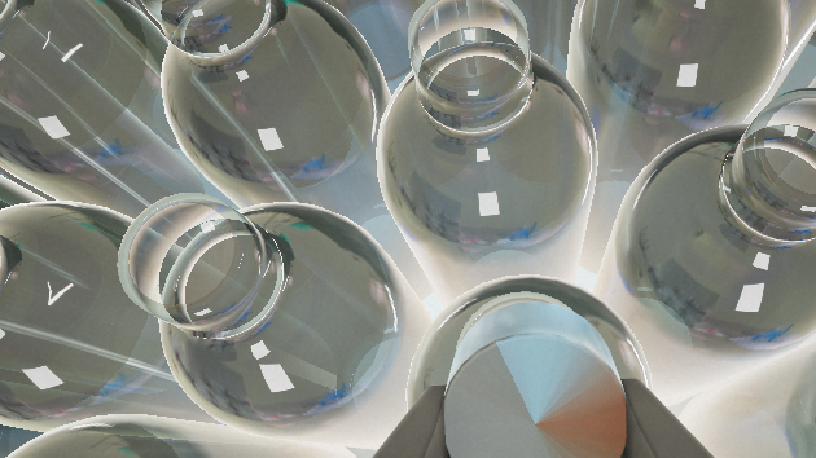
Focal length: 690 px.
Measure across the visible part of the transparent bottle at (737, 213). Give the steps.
Real size ≈ 5.8 cm
Edge pixels: (697, 132), (803, 344)
Size in the image = √((803 − 697)² + (344 − 132)²) = 237 px
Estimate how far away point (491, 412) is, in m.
0.101
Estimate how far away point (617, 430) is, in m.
0.101
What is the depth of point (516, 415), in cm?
10.1
